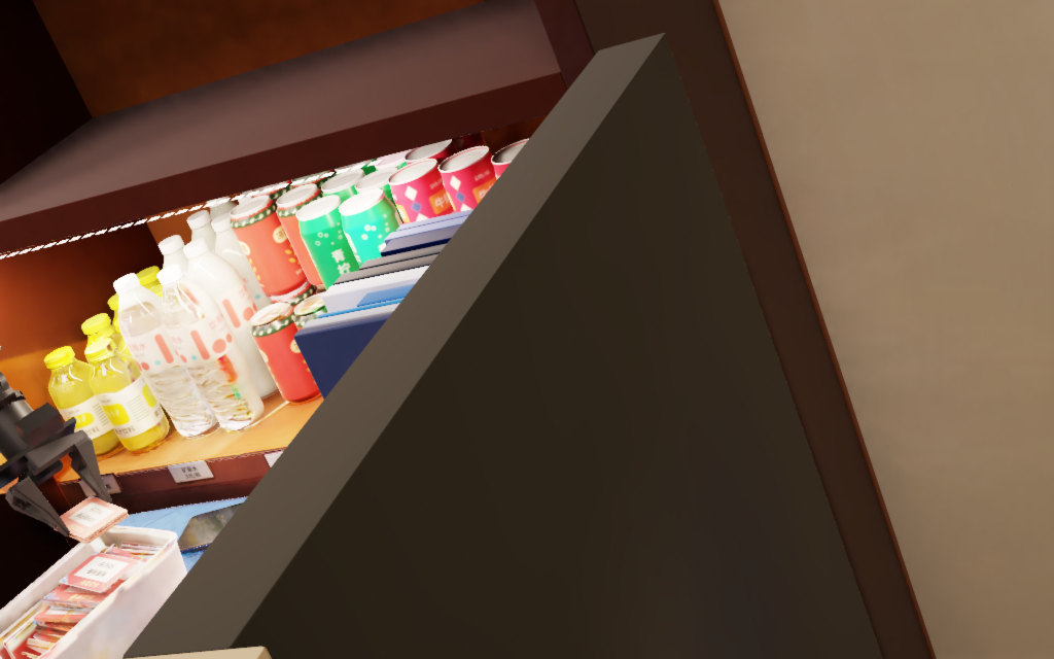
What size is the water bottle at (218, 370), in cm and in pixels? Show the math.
Actual size ≈ 20.4 cm
Edges: (174, 282), (246, 426)
Size in pixels = sqrt((246 - 174)^2 + (426 - 282)^2) = 161 px
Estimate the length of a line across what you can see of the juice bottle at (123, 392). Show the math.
Actual size ≈ 13.2 cm
Edges: (103, 357), (153, 445)
Size in pixels = sqrt((153 - 103)^2 + (445 - 357)^2) = 101 px
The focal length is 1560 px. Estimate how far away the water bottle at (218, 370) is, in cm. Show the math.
Distance from the camera = focal length * actual size / size in pixels = 1560 * 20.4 / 161 = 197.7 cm
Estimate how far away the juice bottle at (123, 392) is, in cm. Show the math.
Distance from the camera = focal length * actual size / size in pixels = 1560 * 13.2 / 101 = 203.9 cm
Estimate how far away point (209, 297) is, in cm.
192.9
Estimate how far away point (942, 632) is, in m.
2.229
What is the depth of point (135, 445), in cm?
202.4
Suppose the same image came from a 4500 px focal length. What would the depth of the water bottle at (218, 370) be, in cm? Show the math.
Distance from the camera = focal length * actual size / size in pixels = 4500 * 20.4 / 161 = 570.2 cm
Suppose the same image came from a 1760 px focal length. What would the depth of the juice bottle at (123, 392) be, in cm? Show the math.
Distance from the camera = focal length * actual size / size in pixels = 1760 * 13.2 / 101 = 230.0 cm
